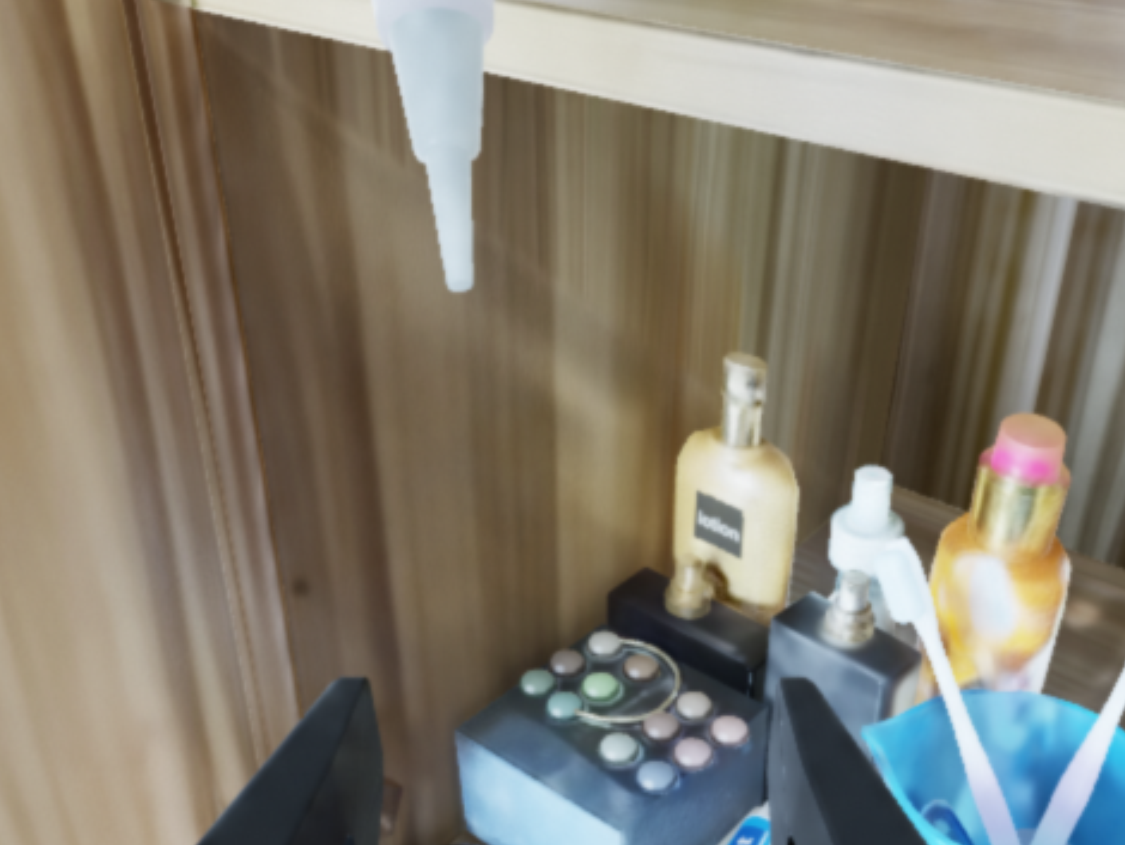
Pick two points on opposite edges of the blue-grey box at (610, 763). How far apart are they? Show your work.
Physical size ~ 12.0 cm
Edge pixels: (505, 691), (720, 839)
Size in the image = sqrt((720 - 505)**2 + (839 - 691)**2) = 261 px
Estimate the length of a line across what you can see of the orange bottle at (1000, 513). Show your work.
Physical size ~ 11.3 cm
Edge pixels: (995, 691), (1004, 418)
Size in the image = sqrt((1004 - 995)**2 + (691 - 418)**2) = 273 px
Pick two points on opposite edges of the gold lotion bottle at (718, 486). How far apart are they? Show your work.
Physical size ~ 6.1 cm
Edge pixels: (675, 483), (799, 492)
Size in the image = sqrt((799 - 675)**2 + (492 - 483)**2) = 124 px
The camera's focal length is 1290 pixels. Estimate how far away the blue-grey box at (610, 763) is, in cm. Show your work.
Distance from the camera = focal length * physical size / size in the image = 1290 * 12.0 / 261 = 59.3 cm
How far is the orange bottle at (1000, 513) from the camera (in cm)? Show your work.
Distance from the camera = focal length * physical size / size in the image = 1290 * 11.3 / 273 = 53.4 cm
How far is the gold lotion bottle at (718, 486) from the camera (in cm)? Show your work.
Distance from the camera = focal length * physical size / size in the image = 1290 * 6.1 / 124 = 63.5 cm
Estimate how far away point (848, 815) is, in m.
0.10
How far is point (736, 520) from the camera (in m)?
0.60
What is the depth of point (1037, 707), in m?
0.54
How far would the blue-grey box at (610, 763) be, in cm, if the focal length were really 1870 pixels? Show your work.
Distance from the camera = focal length * physical size / size in the image = 1870 * 12.0 / 261 = 86.0 cm
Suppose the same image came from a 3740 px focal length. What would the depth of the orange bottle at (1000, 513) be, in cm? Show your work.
Distance from the camera = focal length * physical size / size in the image = 3740 * 11.3 / 273 = 154.8 cm
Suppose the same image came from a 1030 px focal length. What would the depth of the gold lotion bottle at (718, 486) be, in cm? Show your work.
Distance from the camera = focal length * physical size / size in the image = 1030 * 6.1 / 124 = 50.7 cm
